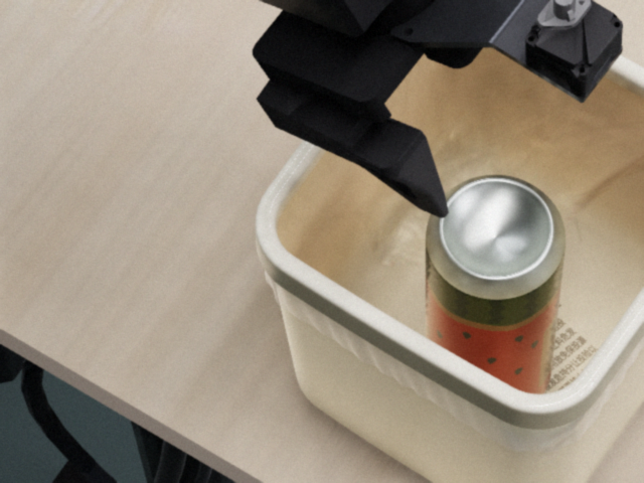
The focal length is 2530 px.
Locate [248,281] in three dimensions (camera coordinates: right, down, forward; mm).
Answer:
(-34, 18, 1175)

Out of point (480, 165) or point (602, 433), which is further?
point (480, 165)

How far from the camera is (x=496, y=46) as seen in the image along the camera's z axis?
34.92 inches

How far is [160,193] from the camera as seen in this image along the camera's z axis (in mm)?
1198

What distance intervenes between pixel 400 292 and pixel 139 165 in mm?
145

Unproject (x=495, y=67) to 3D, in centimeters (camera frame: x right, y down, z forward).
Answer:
(7.6, -7.6, 110.5)

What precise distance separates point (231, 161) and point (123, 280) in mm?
79

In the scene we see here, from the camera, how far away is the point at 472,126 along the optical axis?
1154 millimetres

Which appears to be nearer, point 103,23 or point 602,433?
point 602,433

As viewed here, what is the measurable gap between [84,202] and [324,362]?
6.86 inches

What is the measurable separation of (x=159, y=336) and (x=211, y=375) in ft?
0.104

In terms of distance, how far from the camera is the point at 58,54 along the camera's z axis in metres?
1.235

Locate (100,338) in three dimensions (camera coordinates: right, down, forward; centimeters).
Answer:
(-10.2, 4.5, 116.5)

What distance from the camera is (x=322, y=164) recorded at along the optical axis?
3.465ft

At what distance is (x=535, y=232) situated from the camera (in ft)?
3.337

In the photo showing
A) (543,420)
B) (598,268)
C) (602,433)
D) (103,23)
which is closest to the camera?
(543,420)

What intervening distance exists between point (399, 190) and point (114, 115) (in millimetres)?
270

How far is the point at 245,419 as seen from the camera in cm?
114.4

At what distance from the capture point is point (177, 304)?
3.843ft

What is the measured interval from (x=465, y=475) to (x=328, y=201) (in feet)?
0.433

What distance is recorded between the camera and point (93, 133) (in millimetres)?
1214

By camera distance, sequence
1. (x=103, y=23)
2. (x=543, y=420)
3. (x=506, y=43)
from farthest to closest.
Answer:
1. (x=103, y=23)
2. (x=543, y=420)
3. (x=506, y=43)

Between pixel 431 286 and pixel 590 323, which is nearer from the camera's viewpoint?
pixel 431 286
